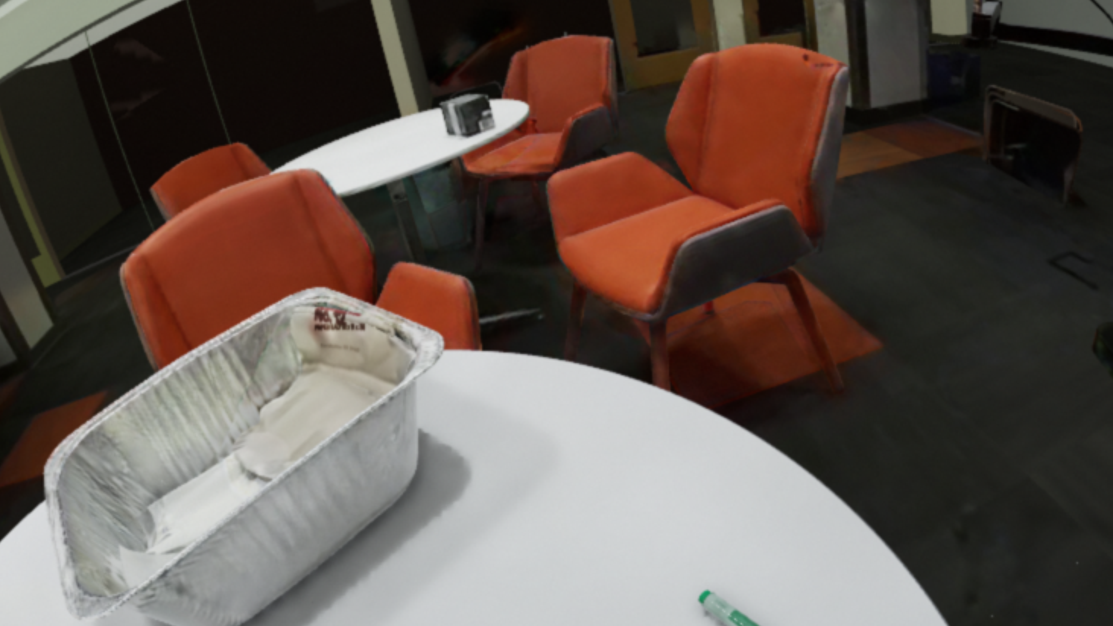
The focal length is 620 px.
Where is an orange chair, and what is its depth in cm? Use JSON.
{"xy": [633, 227], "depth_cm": 147.4}
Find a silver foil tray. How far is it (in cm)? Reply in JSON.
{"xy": [313, 509], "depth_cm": 35.8}
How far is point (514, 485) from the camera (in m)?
0.431
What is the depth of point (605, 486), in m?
0.416
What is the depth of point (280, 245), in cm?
124.3
